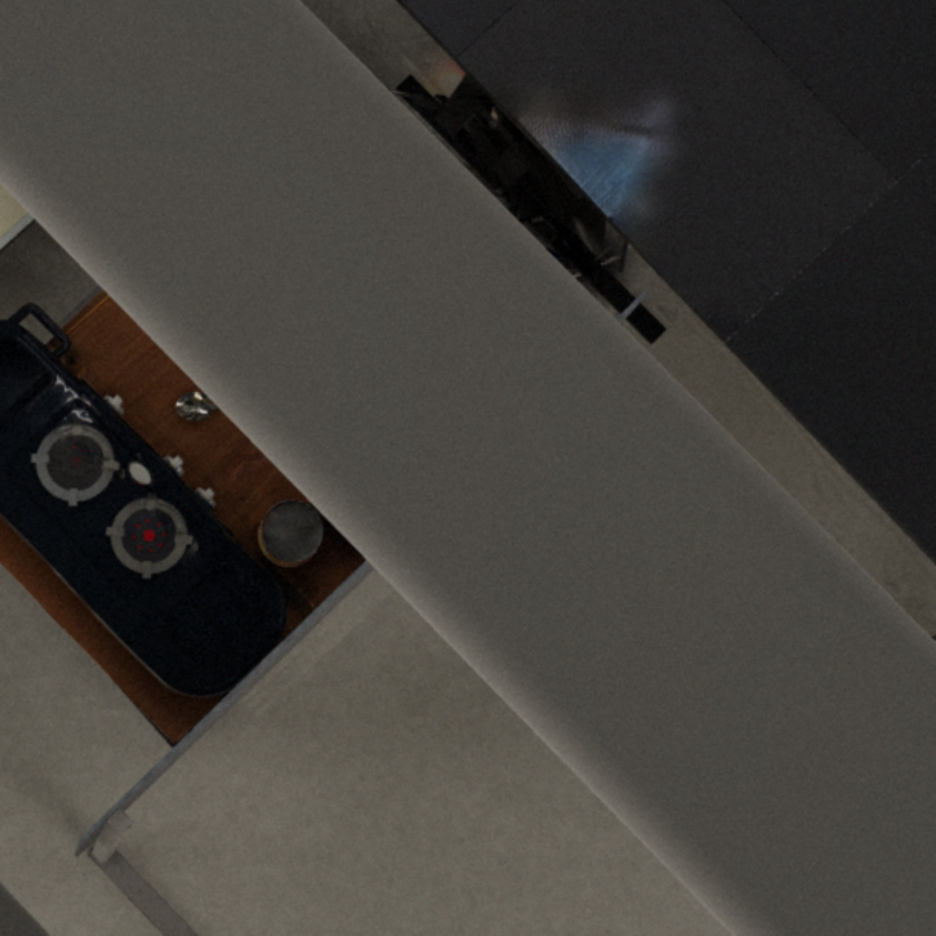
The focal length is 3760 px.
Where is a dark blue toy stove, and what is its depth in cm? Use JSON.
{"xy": [6, 426], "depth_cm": 398.9}
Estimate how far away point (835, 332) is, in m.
4.03
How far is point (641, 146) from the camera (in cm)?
405.4
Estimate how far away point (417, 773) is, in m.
4.67
